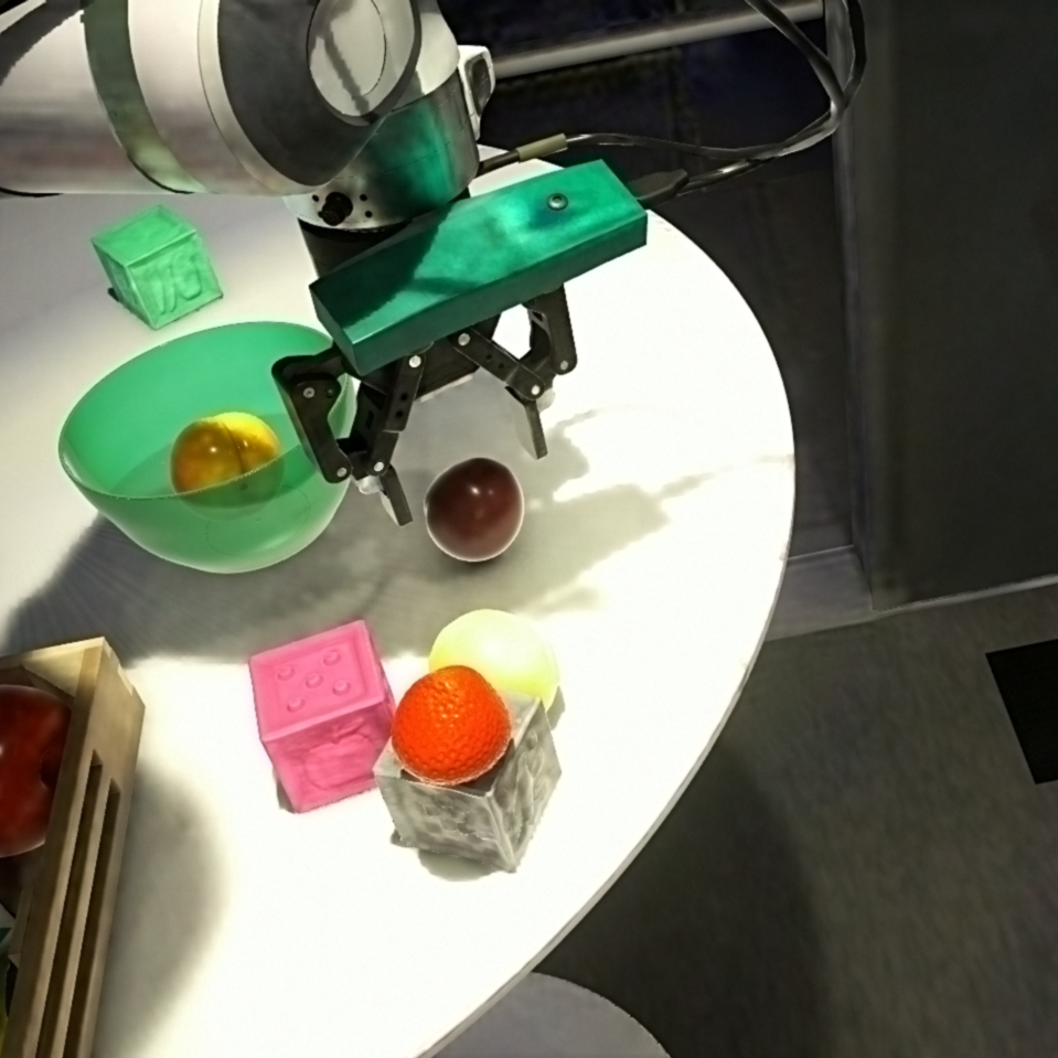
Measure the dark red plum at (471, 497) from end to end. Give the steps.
True span ≈ 5.2 cm
Opposite edges: (465, 460), (483, 560)
Span in the image = sqrt((483 - 465)^2 + (560 - 460)^2) = 102 px
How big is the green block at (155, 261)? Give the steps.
True span ≈ 7.7 cm
Opposite edges: (133, 216), (183, 316)
Span in the image = sqrt((183 - 133)^2 + (316 - 216)^2) = 112 px
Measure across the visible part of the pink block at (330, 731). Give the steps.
True span ≈ 7.4 cm
Opposite edges: (300, 640), (352, 795)
Span in the image = sqrt((352 - 300)^2 + (795 - 640)^2) = 163 px
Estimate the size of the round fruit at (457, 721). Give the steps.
True span ≈ 4.6 cm
Opposite edges: (398, 759), (499, 695)
Span in the image = sqrt((499 - 398)^2 + (759 - 695)^2) = 120 px
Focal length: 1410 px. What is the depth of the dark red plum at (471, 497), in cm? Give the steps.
Depth = focal length * true span / span in the image = 1410 * 5.2 / 102 = 71.9 cm
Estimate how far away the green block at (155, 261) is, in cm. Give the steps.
Depth = focal length * true span / span in the image = 1410 * 7.7 / 112 = 96.9 cm
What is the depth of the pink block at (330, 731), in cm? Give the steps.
Depth = focal length * true span / span in the image = 1410 * 7.4 / 163 = 64.0 cm
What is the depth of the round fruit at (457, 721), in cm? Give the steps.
Depth = focal length * true span / span in the image = 1410 * 4.6 / 120 = 54.0 cm
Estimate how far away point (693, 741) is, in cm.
63.4
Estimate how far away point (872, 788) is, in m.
1.892
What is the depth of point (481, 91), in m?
0.640
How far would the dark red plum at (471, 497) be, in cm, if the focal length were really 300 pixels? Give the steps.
Depth = focal length * true span / span in the image = 300 * 5.2 / 102 = 15.3 cm
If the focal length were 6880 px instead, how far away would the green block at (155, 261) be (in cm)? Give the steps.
Depth = focal length * true span / span in the image = 6880 * 7.7 / 112 = 473.0 cm
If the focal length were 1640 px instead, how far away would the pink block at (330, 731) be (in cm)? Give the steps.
Depth = focal length * true span / span in the image = 1640 * 7.4 / 163 = 74.5 cm
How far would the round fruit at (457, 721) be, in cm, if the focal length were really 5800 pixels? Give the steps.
Depth = focal length * true span / span in the image = 5800 * 4.6 / 120 = 222.3 cm
